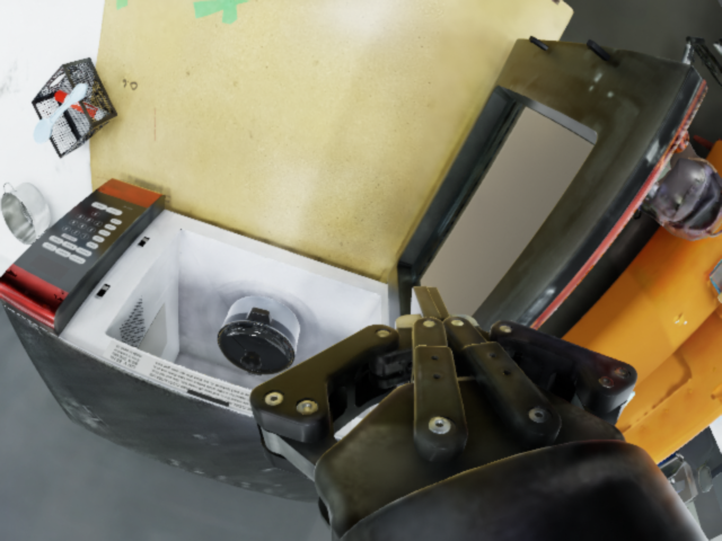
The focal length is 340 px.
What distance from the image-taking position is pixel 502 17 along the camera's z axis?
0.300 metres

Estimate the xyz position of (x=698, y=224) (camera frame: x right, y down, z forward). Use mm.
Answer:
(1227, -166, 795)

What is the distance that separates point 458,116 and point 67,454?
0.922 m

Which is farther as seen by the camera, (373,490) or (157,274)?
(157,274)

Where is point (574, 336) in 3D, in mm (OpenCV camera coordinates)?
(979, 302, 1330)

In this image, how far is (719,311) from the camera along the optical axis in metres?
0.993

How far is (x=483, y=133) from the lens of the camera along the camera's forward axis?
361 millimetres

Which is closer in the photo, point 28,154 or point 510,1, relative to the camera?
point 510,1

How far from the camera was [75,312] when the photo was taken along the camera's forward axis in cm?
27.1

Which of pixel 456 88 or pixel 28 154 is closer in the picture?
pixel 456 88

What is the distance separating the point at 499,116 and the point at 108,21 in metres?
0.537

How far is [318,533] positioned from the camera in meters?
0.567

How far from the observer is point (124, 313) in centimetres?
32.0

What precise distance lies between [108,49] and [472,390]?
1.850 feet

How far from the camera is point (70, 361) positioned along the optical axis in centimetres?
26.9

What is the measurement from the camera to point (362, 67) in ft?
1.157

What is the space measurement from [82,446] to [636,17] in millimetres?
2055
